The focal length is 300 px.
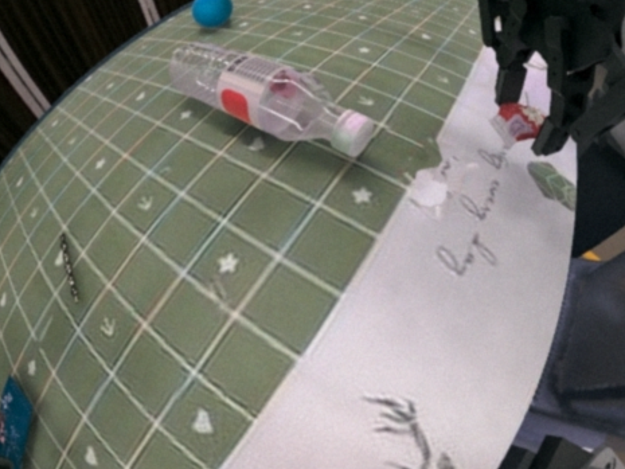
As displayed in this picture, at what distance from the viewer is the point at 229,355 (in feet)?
0.548

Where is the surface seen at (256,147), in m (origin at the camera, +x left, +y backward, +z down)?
(0.047, -0.239, -0.074)

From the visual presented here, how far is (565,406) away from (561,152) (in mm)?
300

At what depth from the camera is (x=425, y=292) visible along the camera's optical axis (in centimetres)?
17.9

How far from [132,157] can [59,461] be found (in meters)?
0.286

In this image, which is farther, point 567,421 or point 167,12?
point 167,12

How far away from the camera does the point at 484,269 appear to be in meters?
0.182

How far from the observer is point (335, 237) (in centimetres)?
19.9

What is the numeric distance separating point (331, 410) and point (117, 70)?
516mm

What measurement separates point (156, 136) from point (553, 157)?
40.3cm

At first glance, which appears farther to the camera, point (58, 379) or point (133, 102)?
point (133, 102)

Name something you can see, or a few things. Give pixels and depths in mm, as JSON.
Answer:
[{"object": "clear plastic bottle", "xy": [274, 94], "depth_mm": 192}, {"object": "blue snack packet", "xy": [22, 405], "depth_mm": 133}, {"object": "red packaged snack", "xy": [512, 126], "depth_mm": 167}, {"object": "blue ball", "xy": [217, 6], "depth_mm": 322}]

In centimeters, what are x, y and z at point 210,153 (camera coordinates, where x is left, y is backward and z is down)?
(8.8, -24.0, -7.0)

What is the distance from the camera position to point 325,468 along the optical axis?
13.4 centimetres

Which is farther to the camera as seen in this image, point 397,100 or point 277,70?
point 397,100

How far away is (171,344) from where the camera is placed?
0.559 feet

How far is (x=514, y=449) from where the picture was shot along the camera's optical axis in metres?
0.138

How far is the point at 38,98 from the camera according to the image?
19.23 inches
